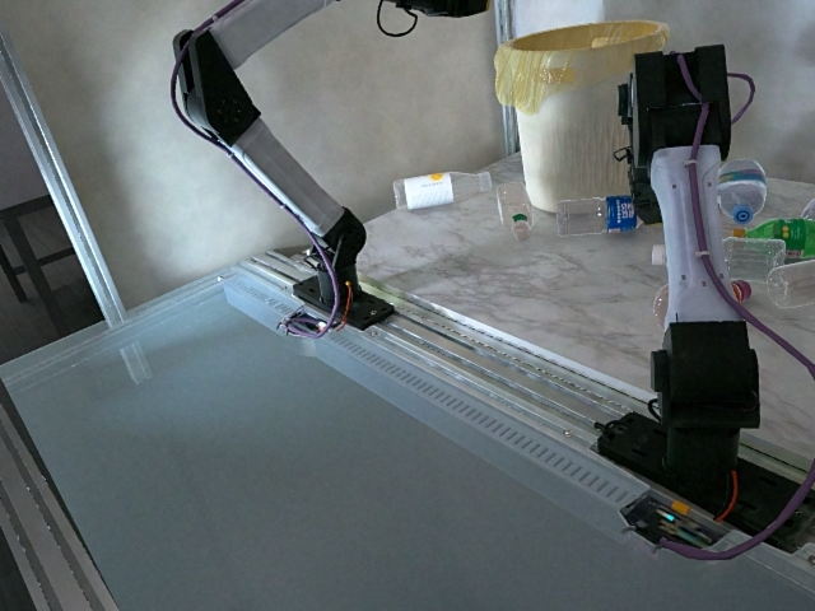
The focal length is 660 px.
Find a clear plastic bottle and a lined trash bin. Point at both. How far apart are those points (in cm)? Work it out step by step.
Clear plastic bottle: at (515, 213), depth ≈ 118.2 cm
Lined trash bin: at (590, 52), depth ≈ 107.9 cm
Difference across the image ≈ 26.9 cm
Depth difference = 118.2 - 107.9 = 10.3 cm
Distance = √(difference across the image² + depth difference²) = √(26.9² + 10.3²) = 28.8 cm
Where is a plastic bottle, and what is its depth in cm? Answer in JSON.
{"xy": [743, 176], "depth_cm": 116.6}
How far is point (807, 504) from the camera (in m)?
0.592
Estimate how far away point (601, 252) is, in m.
1.102
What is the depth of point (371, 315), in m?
1.014
